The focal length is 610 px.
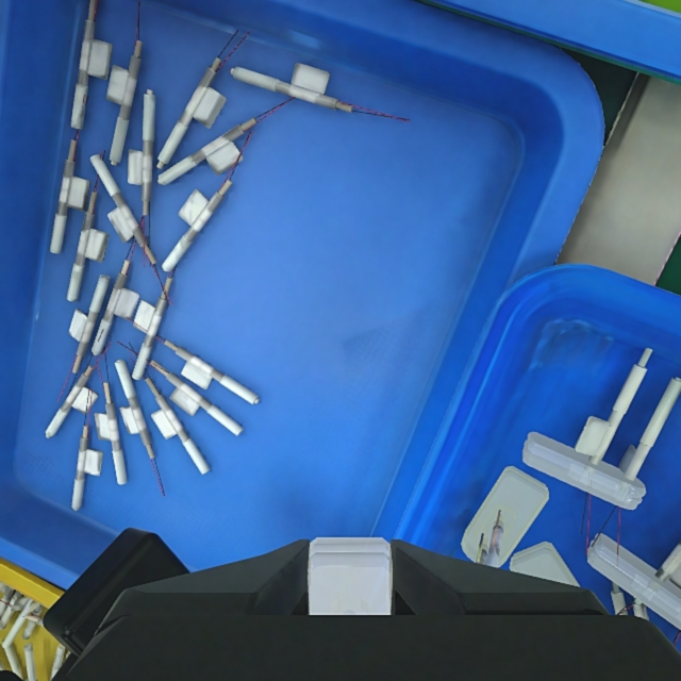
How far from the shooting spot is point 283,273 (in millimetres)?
287

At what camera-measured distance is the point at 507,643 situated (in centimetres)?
7.1

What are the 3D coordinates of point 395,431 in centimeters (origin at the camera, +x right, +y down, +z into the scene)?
(2.7, 4.4, 29.5)

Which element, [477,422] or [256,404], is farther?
[256,404]

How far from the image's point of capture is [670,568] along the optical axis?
0.803 ft

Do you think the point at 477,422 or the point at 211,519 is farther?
the point at 211,519

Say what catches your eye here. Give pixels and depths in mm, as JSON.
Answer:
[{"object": "white tagged stick", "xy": [121, 299], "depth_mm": 310}]

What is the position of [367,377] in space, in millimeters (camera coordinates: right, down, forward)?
(13, 18, 291)

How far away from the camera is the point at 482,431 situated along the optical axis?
0.253 m

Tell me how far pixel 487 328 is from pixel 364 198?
0.082 metres

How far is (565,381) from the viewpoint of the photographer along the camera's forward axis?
0.843ft

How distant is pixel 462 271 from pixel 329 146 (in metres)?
0.080

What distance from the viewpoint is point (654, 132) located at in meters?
0.235

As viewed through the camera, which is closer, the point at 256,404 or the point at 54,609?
the point at 54,609

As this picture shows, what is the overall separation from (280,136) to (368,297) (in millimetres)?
82

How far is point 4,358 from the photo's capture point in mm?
327

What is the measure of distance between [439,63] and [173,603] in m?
0.210

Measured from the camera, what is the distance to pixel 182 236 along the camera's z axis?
0.296m
